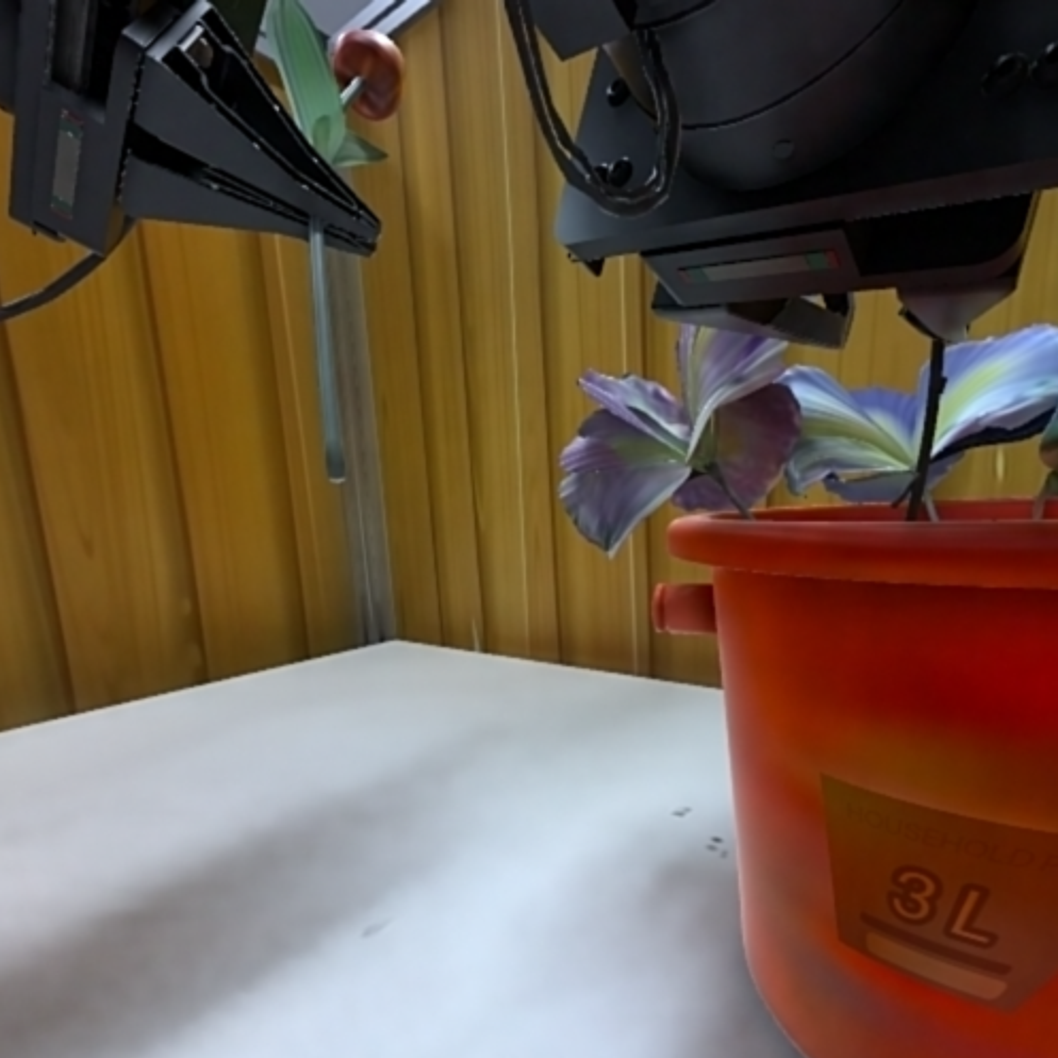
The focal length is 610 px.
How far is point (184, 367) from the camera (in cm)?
63.9
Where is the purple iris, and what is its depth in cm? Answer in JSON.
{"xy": [737, 371], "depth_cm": 19.8}
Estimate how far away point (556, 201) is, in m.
0.572
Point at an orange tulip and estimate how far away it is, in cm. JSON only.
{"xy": [377, 75], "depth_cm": 31.1}
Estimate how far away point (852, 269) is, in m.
0.115
